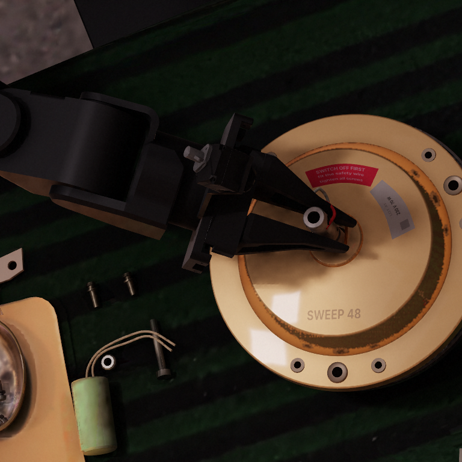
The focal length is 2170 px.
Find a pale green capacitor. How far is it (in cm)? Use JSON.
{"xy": [99, 414], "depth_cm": 158.1}
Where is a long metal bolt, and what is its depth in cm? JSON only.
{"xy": [162, 369], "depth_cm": 159.1}
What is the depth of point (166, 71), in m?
1.662
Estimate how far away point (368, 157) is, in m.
1.503
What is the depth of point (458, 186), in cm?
150.1
